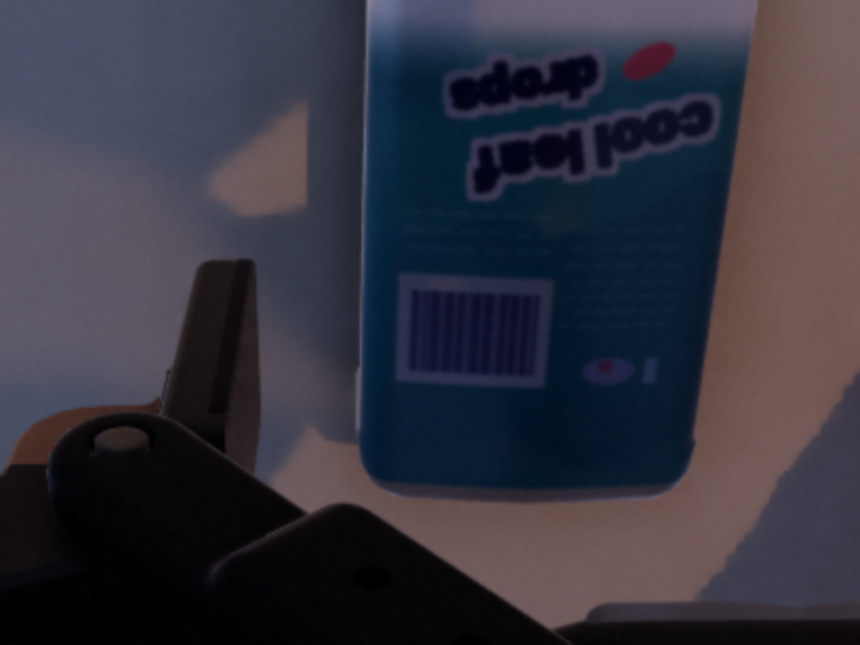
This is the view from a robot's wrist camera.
Measure the gap from the fingertips to the blue box near <480, 318>.

57 millimeters

Fingertips to point <226, 55>, what's the distance?

97 millimeters

fingertips to point <425, 461>, forward component along the approach axis only?

47 millimeters

How much further along its pointing direction must the tool tip go to reach the level of point <495, 530>?

81 millimeters

Point <425, 461>, relative to the gripper: left side or right side?

Left

